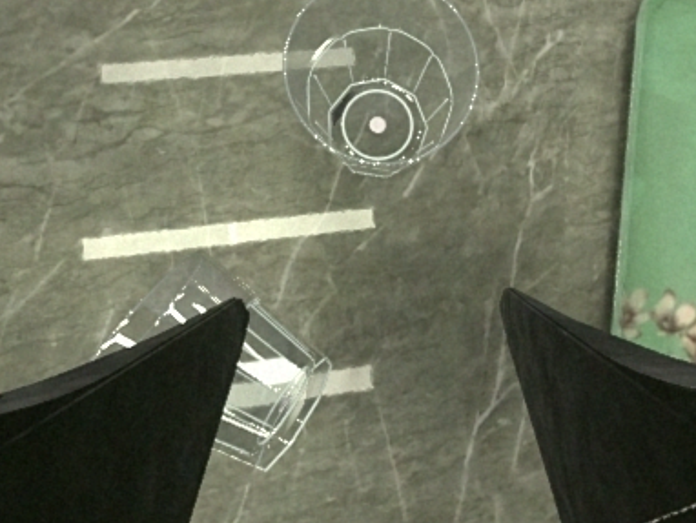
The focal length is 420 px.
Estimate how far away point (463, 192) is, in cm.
26.8
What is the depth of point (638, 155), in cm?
27.6
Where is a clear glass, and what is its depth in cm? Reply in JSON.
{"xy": [398, 92], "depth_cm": 25.9}
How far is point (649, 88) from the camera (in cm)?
27.8
